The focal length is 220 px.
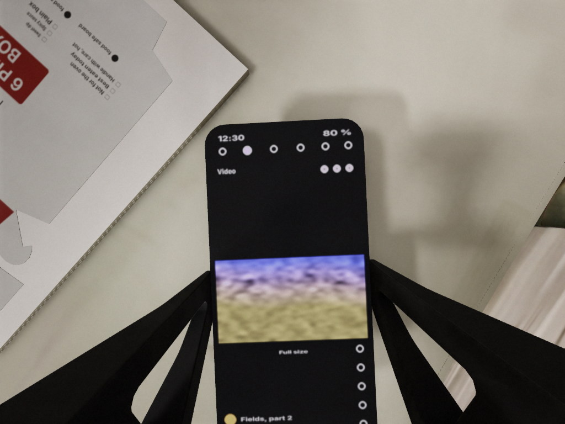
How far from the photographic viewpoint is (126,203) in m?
0.151

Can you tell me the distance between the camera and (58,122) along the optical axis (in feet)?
0.494

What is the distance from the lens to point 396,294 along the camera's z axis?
0.083 meters

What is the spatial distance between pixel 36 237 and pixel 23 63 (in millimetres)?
118

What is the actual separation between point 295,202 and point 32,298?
7.74 inches

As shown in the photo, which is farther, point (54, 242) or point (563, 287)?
point (563, 287)

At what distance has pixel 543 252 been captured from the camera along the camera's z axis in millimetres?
667

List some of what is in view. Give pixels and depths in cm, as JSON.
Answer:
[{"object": "black smartphone", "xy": [279, 197], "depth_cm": 10.7}]

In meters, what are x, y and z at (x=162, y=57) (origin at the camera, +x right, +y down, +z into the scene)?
(-0.080, -0.103, 0.148)

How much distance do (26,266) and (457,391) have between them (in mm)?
1136

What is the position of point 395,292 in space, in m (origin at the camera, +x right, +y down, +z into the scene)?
(0.042, 0.030, 0.083)

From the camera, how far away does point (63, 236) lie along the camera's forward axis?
15.3 centimetres

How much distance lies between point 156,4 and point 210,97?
7.1 cm

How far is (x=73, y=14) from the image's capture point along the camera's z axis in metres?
0.148

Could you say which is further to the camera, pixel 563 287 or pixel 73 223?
pixel 563 287

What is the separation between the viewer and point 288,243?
0.352ft

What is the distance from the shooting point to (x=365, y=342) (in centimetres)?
10.6

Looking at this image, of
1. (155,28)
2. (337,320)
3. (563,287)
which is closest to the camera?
(337,320)
